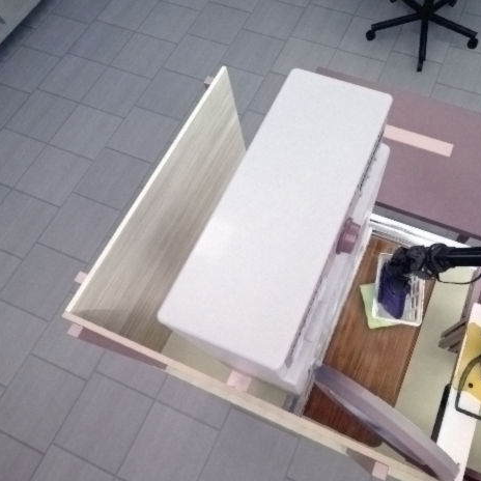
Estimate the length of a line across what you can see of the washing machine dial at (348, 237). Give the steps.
Physical size: about 3.9 cm
Opposite edges: (343, 251), (354, 222)
Apparent size = sqrt((354 - 343)^2 + (251 - 222)^2) = 31 px
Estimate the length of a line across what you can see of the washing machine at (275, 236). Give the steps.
Physical size: about 39.6 cm
Opposite edges: (226, 366), (336, 79)
Apparent size = sqrt((336 - 226)^2 + (366 - 79)^2) = 307 px
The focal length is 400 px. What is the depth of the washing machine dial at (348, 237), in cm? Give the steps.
Depth = focal length * physical size / apparent size = 400 * 3.9 / 31 = 50.3 cm
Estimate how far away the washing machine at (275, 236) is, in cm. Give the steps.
Depth = focal length * physical size / apparent size = 400 * 39.6 / 307 = 51.6 cm
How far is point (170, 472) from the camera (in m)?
1.569
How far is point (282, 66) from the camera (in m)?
2.355
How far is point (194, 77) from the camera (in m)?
2.347
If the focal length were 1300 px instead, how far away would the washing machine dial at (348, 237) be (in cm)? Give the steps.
Depth = focal length * physical size / apparent size = 1300 * 3.9 / 31 = 163.5 cm
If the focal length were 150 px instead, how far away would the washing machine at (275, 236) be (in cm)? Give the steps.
Depth = focal length * physical size / apparent size = 150 * 39.6 / 307 = 19.3 cm
